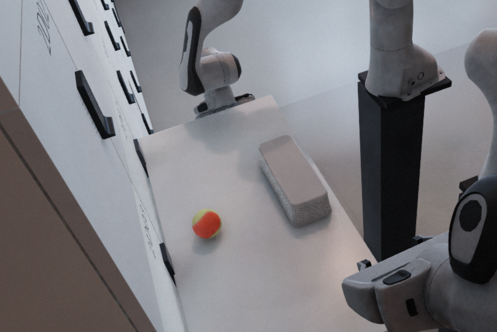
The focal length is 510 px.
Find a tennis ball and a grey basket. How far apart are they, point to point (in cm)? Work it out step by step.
Tennis ball: pixel (207, 224), depth ≈ 109.9 cm
Grey basket: pixel (285, 181), depth ≈ 115.1 cm
Gap across the image ≈ 19.0 cm
Depth gap = 115.1 - 109.9 = 5.2 cm
Straight-line distance = sqrt(gap across the image^2 + depth gap^2) = sqrt(19.0^2 + 5.2^2) = 19.7 cm
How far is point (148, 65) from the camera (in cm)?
320.3
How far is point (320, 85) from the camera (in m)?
2.805
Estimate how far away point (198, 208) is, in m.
1.212
